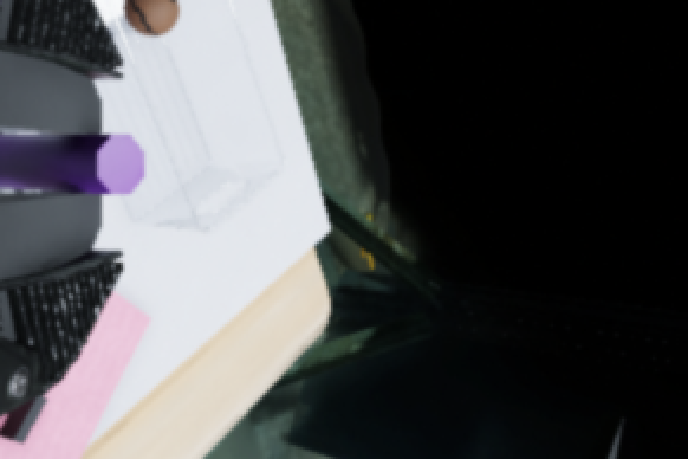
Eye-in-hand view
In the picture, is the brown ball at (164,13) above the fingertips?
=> Yes
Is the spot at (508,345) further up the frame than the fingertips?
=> No
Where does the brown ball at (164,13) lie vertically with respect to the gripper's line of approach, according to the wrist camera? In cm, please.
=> Up: 9.8 centimeters
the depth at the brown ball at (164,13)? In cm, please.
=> About 51.8 centimeters
